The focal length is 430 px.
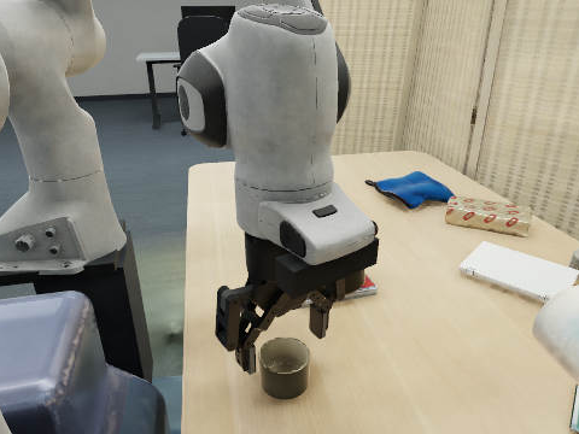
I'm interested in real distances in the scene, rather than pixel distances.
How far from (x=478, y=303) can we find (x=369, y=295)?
0.15 metres

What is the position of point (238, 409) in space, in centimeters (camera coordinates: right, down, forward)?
(-5.4, 20.1, 45.0)

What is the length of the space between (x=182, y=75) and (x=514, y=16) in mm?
888

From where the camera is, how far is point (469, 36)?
111.5 centimetres

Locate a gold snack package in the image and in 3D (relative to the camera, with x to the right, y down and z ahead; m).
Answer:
(468, 213), at (0.340, -0.006, 0.833)

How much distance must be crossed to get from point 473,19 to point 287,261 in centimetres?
103.1

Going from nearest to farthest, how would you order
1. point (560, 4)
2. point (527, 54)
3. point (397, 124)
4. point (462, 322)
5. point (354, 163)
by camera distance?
point (462, 322)
point (560, 4)
point (527, 54)
point (354, 163)
point (397, 124)

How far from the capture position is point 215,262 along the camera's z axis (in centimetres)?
72.1

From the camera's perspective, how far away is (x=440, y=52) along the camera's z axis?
130.4 cm

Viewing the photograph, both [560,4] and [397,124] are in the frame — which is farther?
[397,124]

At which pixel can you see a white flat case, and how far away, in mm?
[521,274], 657 mm

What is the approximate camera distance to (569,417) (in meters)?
0.45

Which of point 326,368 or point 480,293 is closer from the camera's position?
point 326,368

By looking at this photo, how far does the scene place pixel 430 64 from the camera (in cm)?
139.1

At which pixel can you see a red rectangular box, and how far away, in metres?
[363, 291], 0.626 metres

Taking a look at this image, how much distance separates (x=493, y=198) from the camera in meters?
0.97

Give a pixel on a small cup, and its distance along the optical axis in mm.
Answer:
[276, 362], 502 mm

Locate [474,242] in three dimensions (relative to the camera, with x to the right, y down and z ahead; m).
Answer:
(0.331, 0.046, 0.784)

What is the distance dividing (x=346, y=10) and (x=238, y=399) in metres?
1.41

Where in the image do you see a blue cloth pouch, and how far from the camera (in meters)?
(404, 186), 0.971 meters

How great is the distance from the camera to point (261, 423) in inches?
17.12

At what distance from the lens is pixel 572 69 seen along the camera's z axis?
907 millimetres
